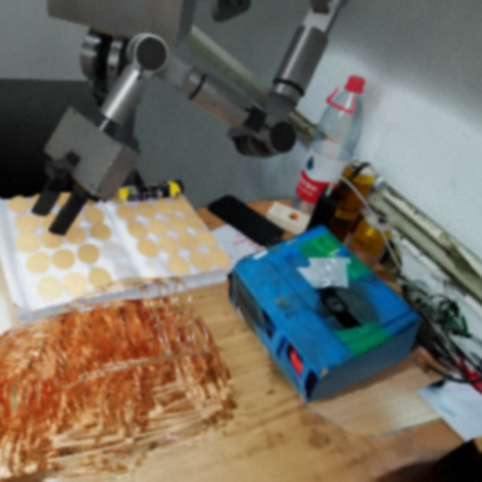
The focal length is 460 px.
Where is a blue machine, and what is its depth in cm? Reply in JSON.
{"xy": [295, 313], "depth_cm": 69.5}
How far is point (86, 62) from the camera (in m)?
1.07
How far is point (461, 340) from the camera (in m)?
0.82
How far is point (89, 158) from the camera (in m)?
0.68
